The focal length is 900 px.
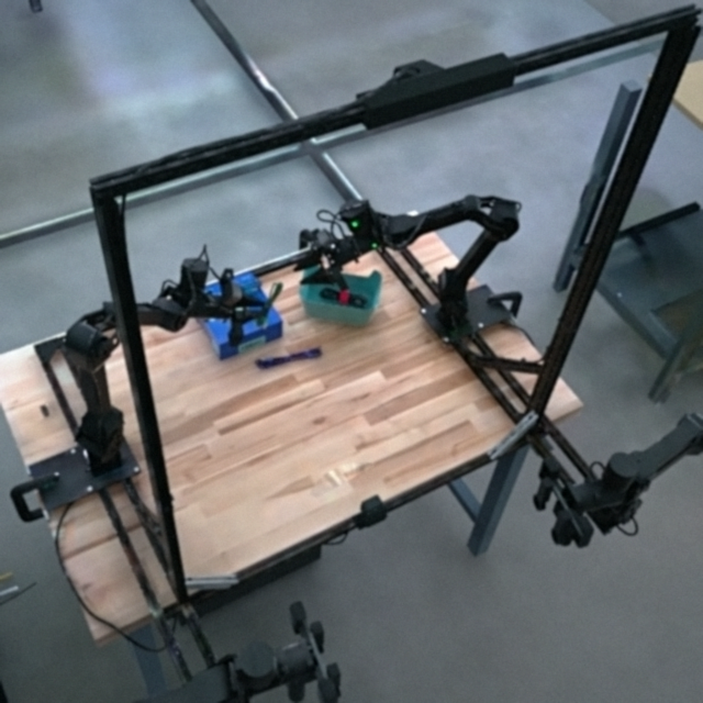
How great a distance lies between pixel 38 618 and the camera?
2.585 m

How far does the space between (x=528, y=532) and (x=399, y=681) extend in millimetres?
647

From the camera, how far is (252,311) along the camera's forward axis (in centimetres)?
201.0

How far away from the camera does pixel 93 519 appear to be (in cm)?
189.7

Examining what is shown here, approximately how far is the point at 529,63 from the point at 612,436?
218.1 cm

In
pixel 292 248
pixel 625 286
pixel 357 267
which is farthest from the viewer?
pixel 292 248

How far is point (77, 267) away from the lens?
3448 millimetres

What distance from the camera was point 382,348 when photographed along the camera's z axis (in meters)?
2.240

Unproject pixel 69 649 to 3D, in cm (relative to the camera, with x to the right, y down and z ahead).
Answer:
(-79.5, 84.2, 253.7)

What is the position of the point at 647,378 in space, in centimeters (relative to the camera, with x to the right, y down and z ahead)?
(108.6, 9.9, 329.8)

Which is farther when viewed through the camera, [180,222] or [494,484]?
[180,222]

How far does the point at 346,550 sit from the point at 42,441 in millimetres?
1112

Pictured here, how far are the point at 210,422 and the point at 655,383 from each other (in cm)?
178.3

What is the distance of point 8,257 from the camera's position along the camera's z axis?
3.455 meters

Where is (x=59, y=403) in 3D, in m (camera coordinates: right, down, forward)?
(-0.665, 0.119, 2.048)

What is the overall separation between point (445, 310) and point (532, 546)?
1.018 metres

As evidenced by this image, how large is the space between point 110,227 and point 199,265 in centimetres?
93.3

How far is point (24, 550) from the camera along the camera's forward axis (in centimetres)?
271.2

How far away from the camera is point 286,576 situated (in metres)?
2.719

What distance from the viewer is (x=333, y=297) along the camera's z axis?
2.308m

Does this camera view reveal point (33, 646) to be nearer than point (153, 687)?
No

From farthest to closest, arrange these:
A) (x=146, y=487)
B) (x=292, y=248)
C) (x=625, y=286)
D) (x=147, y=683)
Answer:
1. (x=292, y=248)
2. (x=625, y=286)
3. (x=147, y=683)
4. (x=146, y=487)
